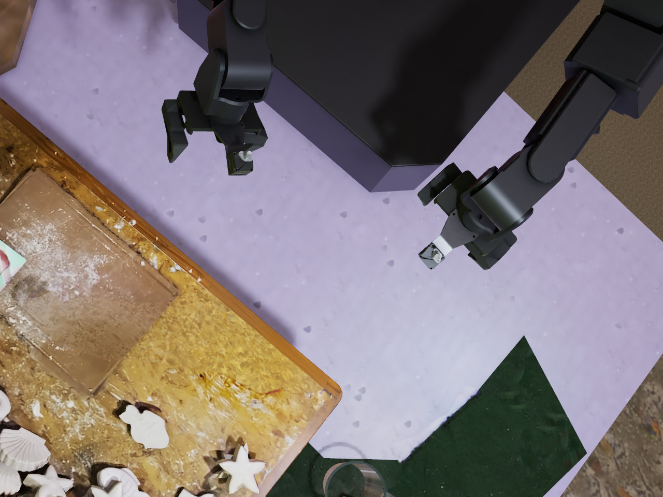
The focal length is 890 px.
Estimate how far from the lens the starfish at (39,485) is.
=> 1.23 m.
Which object lies further away from the lens, the clear cup or the green square slab at (15,257)?
=> The clear cup.
I need the width of the white fish cast at (147,432).
=> 0.05 m.
